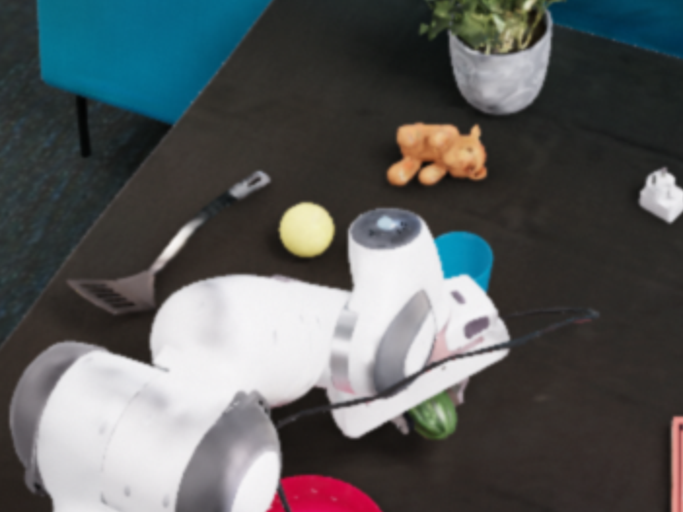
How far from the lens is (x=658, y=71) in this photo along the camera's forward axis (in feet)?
7.585

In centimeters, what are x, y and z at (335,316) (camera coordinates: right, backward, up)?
(-0.6, -166.4, -5.7)

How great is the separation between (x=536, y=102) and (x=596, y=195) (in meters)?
0.179

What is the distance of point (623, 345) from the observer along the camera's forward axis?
202.7cm

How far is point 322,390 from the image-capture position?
2013mm

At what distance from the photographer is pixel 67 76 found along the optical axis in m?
2.880

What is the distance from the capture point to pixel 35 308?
211.8 centimetres

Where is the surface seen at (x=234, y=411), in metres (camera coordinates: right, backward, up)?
(-0.079, -1.305, -0.115)

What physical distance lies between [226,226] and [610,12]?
598 mm

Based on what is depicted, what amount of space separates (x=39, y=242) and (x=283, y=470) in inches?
43.99

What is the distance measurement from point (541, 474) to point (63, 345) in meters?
0.728

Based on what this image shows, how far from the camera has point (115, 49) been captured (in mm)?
2802

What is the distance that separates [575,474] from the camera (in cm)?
191.9

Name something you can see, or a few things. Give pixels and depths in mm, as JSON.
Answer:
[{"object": "green plant", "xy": [481, 59], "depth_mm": 2181}, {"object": "small white block", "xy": [670, 207], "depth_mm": 2123}, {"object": "orange toy bear", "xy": [442, 148], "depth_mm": 2191}]

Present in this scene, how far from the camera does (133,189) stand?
2235mm
